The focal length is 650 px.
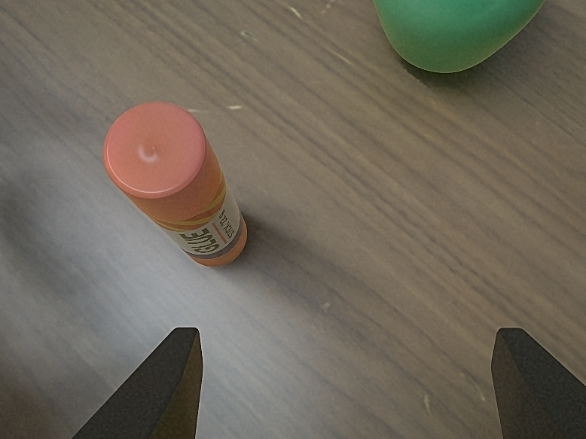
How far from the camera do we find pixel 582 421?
0.09m

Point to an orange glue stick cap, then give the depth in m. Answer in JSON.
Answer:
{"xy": [157, 159], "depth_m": 0.169}

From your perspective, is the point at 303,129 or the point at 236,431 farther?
the point at 303,129

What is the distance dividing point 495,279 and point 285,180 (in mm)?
96

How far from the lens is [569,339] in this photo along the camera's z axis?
0.838 feet

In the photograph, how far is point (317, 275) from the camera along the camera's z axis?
10.44 inches

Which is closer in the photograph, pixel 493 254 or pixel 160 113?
pixel 160 113

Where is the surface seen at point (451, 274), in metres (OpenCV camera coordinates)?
(0.064, 0.022, 0.263)

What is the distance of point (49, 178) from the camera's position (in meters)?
0.28

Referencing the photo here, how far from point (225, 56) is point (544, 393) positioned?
228 mm

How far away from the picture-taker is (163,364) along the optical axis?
0.343ft

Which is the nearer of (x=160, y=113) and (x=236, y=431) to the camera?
(x=160, y=113)

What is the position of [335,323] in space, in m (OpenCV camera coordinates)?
(0.017, 0.041, 0.260)

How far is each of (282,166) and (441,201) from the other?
0.07 m

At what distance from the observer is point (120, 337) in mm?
262

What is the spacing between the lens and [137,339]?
0.26 metres

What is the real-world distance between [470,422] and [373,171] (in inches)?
4.20

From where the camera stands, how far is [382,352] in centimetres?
25.7
